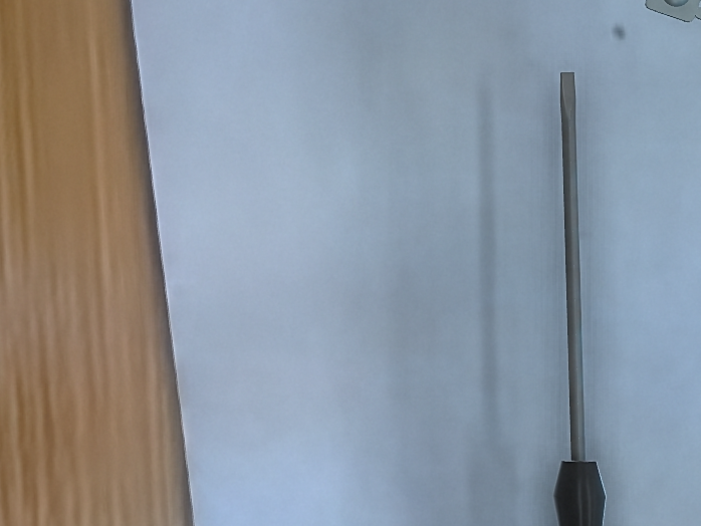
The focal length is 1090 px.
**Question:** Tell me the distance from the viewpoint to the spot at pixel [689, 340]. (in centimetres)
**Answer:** 21.2 cm.

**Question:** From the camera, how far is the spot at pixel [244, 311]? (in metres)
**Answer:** 0.212 m.

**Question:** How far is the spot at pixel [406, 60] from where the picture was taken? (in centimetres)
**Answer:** 21.7 cm.

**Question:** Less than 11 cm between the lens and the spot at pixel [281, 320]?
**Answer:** No.

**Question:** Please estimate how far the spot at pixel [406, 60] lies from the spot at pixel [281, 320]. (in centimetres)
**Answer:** 5.7 cm.

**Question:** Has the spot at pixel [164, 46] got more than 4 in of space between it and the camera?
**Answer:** Yes.

